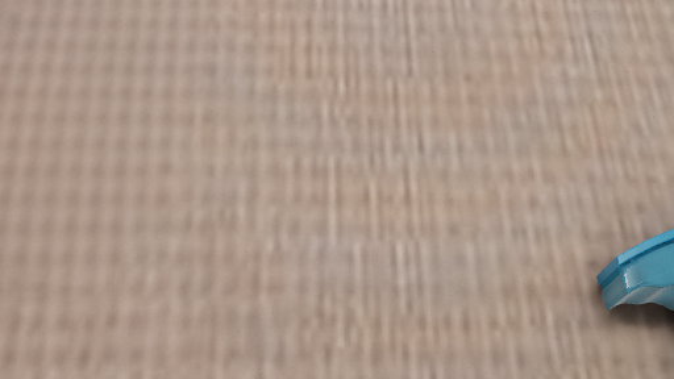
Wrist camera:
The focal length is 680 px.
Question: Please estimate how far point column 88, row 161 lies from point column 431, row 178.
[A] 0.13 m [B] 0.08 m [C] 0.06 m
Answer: [A]

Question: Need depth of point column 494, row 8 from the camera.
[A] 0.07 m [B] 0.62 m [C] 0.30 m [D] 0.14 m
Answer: [C]

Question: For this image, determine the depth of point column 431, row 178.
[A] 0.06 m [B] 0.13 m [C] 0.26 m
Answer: [C]

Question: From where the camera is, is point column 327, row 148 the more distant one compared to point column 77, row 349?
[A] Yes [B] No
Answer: [A]

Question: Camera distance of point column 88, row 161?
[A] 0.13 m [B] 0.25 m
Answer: [B]

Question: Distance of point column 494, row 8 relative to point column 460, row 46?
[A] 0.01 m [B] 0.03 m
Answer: [B]

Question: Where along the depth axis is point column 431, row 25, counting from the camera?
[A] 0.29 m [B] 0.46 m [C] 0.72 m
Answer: [A]

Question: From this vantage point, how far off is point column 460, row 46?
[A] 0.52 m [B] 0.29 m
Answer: [B]

